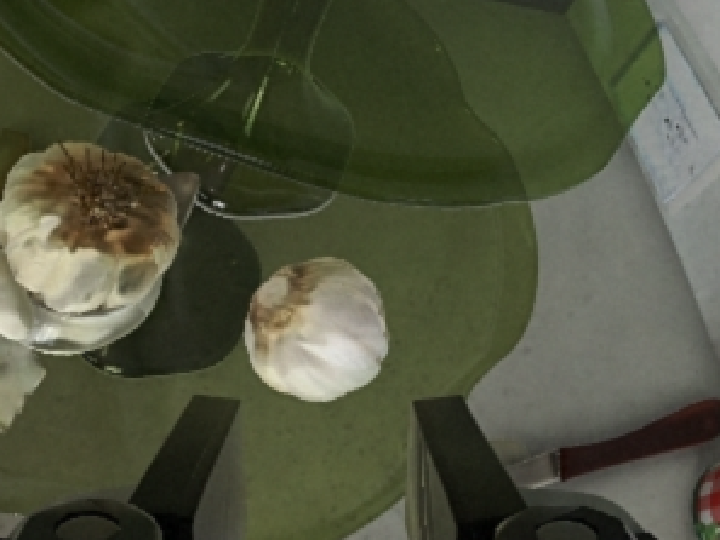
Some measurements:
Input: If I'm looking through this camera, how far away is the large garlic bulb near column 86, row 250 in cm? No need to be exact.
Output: 16
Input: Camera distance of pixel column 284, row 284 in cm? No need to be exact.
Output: 20
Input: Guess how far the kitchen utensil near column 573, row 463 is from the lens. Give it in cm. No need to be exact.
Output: 37
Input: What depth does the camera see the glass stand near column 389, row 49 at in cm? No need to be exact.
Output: 15
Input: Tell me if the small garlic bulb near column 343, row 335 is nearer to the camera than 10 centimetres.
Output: nope
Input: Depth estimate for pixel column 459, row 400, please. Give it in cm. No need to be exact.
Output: 9
